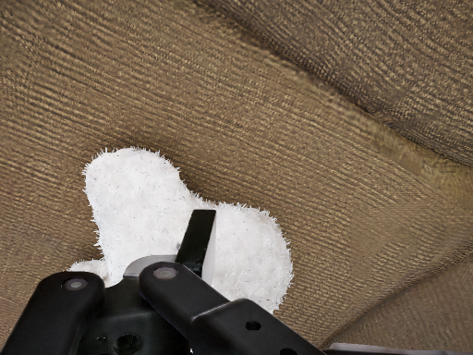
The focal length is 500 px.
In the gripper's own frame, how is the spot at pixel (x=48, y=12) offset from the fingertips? In the gripper's own frame, the offset from the fingertips to the spot at pixel (x=48, y=12) is 5.0 inches to the left, 2.6 inches up and 3.1 inches forward.
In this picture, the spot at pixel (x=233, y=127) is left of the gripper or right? For alignment with the spot at pixel (x=233, y=127), the direction of travel is left.
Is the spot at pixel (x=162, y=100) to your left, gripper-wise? Yes
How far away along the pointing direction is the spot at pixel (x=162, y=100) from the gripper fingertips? The spot at pixel (x=162, y=100) lies ahead of the gripper tips, along the gripper axis, by 3.8 inches.
